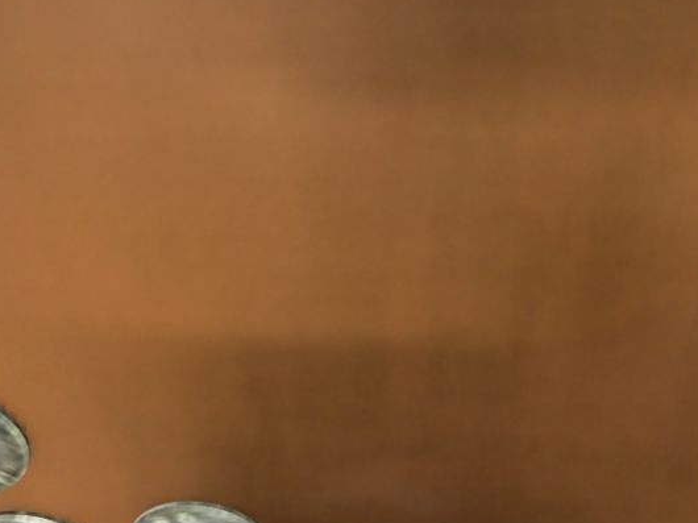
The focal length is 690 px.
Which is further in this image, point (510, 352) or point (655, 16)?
point (510, 352)

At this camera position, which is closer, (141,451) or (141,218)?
(141,218)

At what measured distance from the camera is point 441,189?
0.084 meters

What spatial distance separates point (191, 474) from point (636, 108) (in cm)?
8.8

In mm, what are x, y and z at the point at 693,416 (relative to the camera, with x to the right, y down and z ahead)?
(54, 24, 104)

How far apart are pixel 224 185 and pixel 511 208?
0.035m

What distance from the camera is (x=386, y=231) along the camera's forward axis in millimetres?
88

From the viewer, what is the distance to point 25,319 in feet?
0.323

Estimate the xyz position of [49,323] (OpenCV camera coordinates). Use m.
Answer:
(-0.042, 0.009, 0.099)

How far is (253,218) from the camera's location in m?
0.087

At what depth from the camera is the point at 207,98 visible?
3.12 inches

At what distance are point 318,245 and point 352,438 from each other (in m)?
0.037

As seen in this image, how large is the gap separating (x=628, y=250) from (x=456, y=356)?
0.092 ft

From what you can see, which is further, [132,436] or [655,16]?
[132,436]

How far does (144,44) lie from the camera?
76 millimetres

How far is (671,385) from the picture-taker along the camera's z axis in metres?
0.100

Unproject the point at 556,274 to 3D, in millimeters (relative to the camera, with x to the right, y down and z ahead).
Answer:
(28, 2, 90)

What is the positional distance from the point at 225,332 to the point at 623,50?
0.062 meters

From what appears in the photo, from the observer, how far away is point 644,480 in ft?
0.370

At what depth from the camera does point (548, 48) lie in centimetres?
7.4

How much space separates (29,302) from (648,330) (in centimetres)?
8.6
